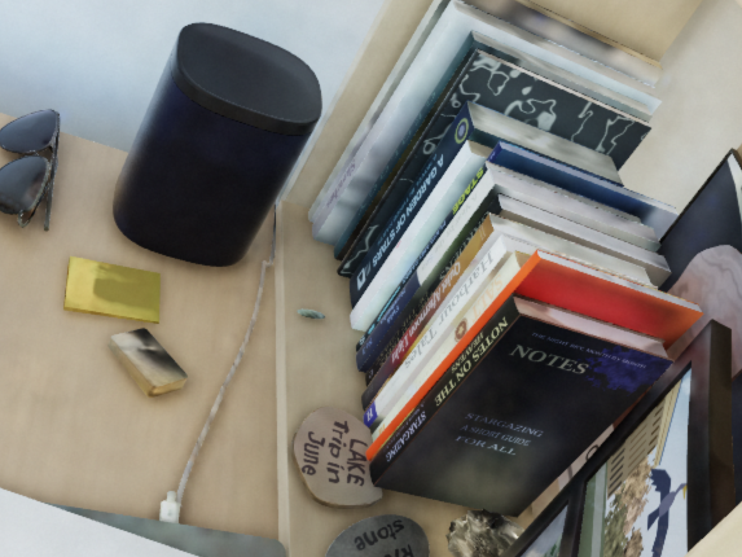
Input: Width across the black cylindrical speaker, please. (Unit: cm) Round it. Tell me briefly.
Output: Around 12 cm across.
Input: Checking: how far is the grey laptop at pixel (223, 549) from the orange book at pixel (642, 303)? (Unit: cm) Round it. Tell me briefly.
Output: Close to 31 cm.
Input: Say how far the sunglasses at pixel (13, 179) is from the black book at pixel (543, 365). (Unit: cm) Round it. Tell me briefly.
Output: My estimate is 44 cm.
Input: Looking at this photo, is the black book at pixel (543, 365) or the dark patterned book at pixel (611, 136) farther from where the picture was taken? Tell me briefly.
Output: The dark patterned book is further.
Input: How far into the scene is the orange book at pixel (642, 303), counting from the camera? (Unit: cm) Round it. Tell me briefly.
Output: Somewhere near 68 cm.
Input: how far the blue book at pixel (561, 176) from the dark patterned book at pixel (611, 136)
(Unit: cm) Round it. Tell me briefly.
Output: Around 10 cm.
